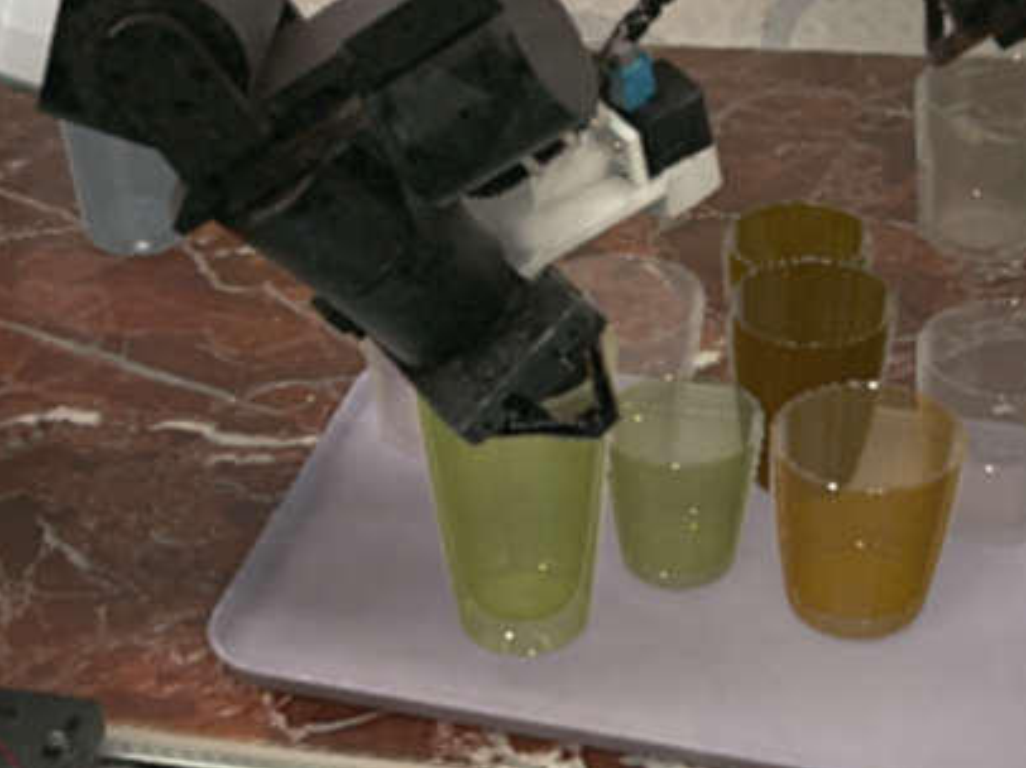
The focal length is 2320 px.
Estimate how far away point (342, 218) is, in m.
0.777
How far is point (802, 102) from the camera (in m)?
1.438
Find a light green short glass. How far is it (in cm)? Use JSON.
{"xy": [701, 504], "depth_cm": 103.0}
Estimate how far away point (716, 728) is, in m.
1.000
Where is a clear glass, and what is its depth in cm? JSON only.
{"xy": [991, 137], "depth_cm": 121.8}
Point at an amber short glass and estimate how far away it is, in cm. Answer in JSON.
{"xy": [827, 445], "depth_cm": 104.4}
